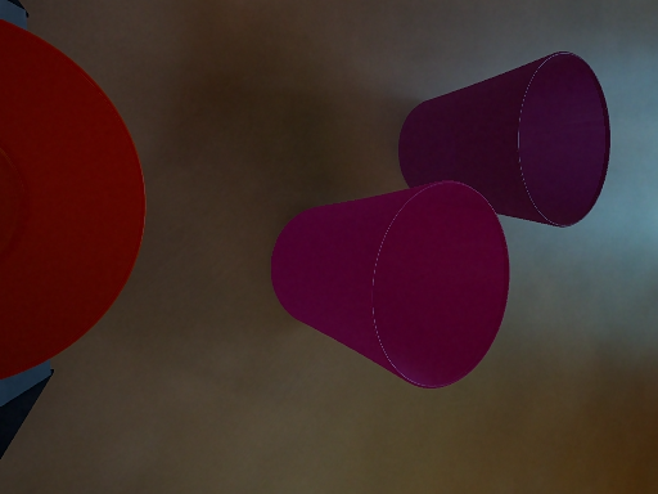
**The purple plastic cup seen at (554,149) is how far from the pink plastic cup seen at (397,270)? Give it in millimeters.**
~109mm

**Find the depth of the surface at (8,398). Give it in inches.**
The camera is 5.1in from the surface at (8,398).

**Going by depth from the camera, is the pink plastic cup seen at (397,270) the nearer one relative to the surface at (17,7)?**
No

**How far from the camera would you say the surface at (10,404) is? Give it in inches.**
About 5.2in from the camera.

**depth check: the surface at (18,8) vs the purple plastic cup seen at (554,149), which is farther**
The purple plastic cup seen at (554,149) is deeper.

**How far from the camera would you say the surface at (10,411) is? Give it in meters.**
Depth: 0.131m.

